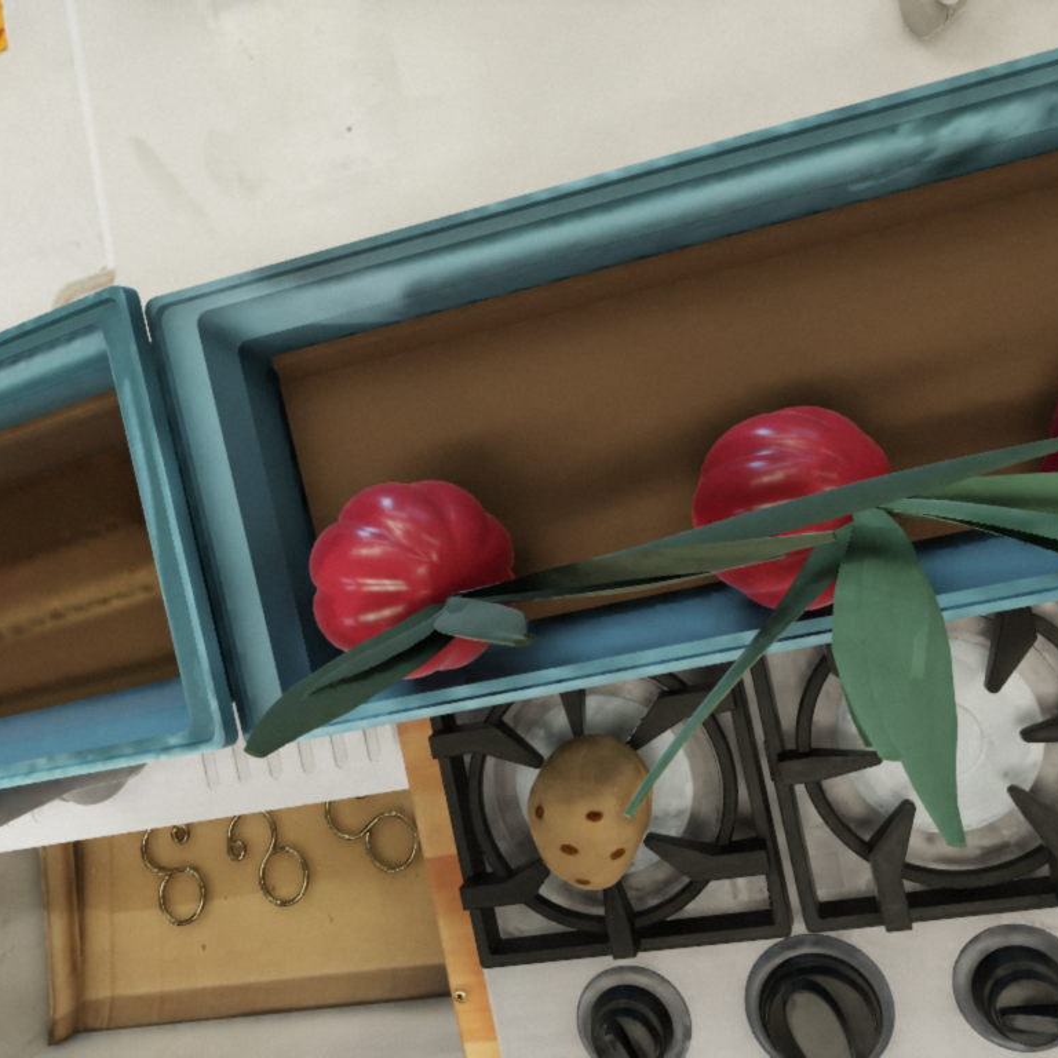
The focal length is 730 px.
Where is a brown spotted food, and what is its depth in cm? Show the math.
Position in the image: (597, 830)
Opposite edges: (556, 874), (622, 742)
Size in the image = sqrt((622 - 556)^2 + (874 - 742)^2) = 148 px
Actual size: about 5.5 cm
Depth = focal length * actual size / size in the image = 730 * 5.5 / 148 = 27.1 cm
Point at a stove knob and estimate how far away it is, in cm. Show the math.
Position in the image: (813, 1014)
Opposite edges: (757, 1005), (881, 1005)
Size in the image = 881 - 757 = 124 px
Actual size: about 5.0 cm
Depth = focal length * actual size / size in the image = 730 * 5.0 / 124 = 29.4 cm
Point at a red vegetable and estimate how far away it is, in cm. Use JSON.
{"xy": [416, 610], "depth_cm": 13.4}
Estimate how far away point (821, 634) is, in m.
0.145
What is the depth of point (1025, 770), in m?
0.283
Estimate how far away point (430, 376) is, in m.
0.176
